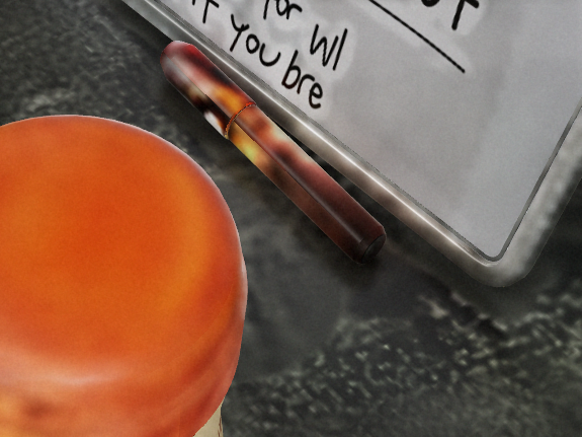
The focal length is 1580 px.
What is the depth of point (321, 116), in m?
0.546
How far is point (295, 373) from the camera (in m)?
0.502
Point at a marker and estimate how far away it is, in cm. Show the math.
Position in the image: (332, 201)
Opposite edges: (236, 115), (377, 253)
Size in the image = √((377 − 236)² + (253 − 115)²) = 197 px
Actual size ≈ 7.0 cm
Depth = focal length × actual size / size in the image = 1580 × 7.0 / 197 = 56.1 cm
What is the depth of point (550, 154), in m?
0.487
